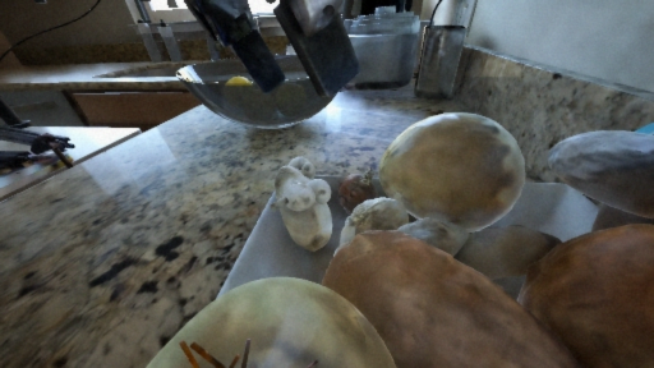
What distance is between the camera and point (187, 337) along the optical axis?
59mm

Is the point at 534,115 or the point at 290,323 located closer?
the point at 290,323

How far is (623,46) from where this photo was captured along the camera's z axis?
0.201 metres

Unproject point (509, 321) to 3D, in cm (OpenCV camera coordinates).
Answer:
(6.9, 5.2, 8.5)

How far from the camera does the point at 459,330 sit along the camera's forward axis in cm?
8.6

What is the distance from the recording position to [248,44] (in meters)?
0.156

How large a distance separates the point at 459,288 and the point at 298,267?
0.110 metres

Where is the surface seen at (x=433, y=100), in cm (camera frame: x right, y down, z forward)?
(24.6, -19.3, 52.1)

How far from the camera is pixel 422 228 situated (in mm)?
131

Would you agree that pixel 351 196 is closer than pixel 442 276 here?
No

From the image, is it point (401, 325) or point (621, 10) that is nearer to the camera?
point (401, 325)

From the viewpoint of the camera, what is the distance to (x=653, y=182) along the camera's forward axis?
3.31 inches

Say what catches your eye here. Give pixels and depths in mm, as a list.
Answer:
- onion (427, 173): 142 mm

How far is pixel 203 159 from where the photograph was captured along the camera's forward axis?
0.337 metres

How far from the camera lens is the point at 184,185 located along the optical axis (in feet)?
0.923

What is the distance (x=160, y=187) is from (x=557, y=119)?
0.463 m

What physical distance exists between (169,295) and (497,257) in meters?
0.219
